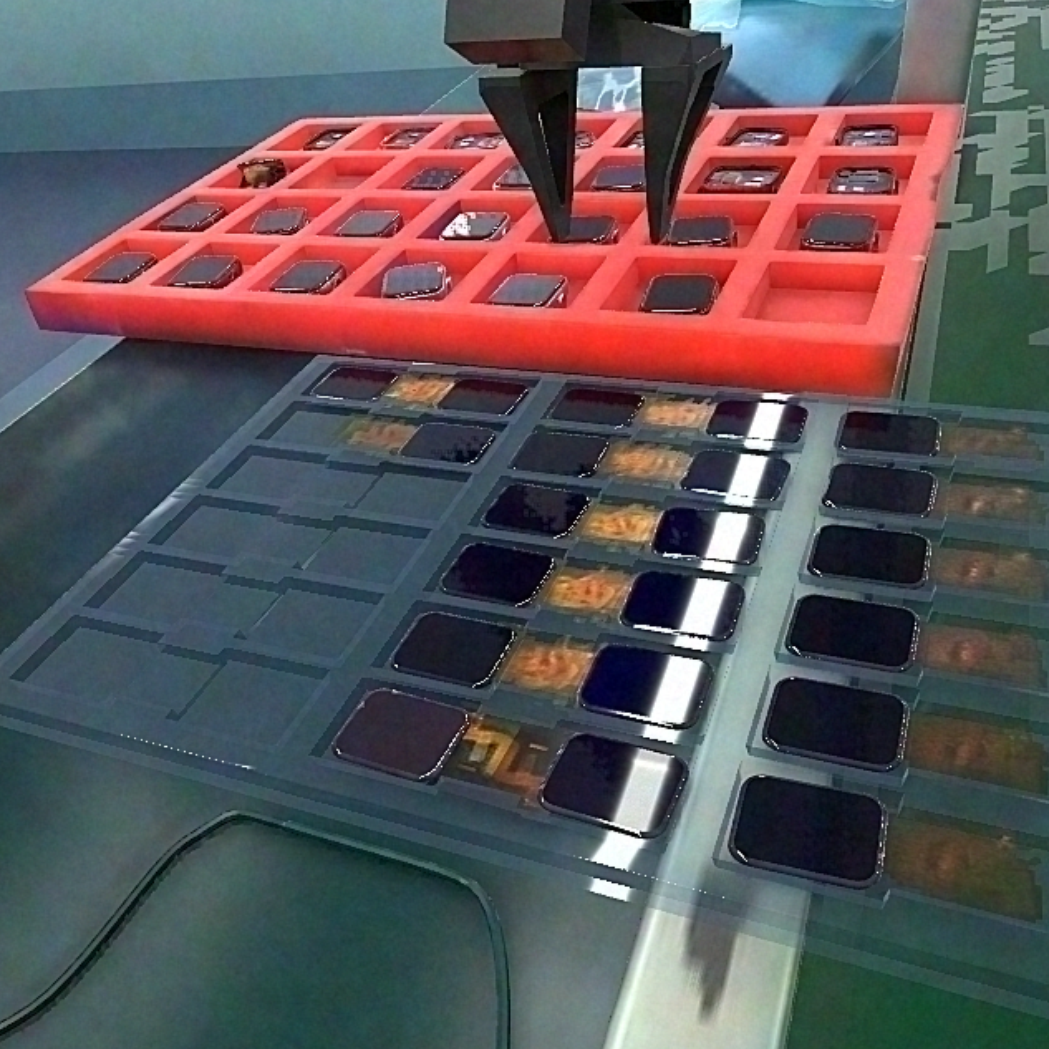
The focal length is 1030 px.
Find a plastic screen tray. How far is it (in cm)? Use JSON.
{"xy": [345, 570], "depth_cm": 41.3}
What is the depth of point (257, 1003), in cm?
27.5
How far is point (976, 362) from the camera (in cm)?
47.9
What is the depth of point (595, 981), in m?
0.267
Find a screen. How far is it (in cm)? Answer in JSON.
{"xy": [786, 416], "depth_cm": 44.9}
